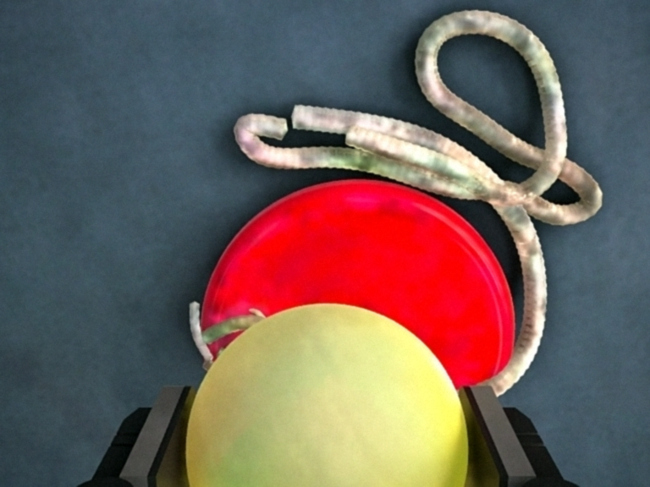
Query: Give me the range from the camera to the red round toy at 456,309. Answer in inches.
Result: 8.0 in or so.
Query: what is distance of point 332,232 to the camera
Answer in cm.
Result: 19.6 cm.
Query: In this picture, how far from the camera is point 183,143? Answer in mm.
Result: Point 183,143 sits about 206 mm away.
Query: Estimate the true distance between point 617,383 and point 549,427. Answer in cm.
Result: roughly 2.8 cm
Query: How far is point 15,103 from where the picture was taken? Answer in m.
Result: Around 0.203 m.
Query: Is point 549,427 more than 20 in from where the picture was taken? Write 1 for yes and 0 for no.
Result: 0
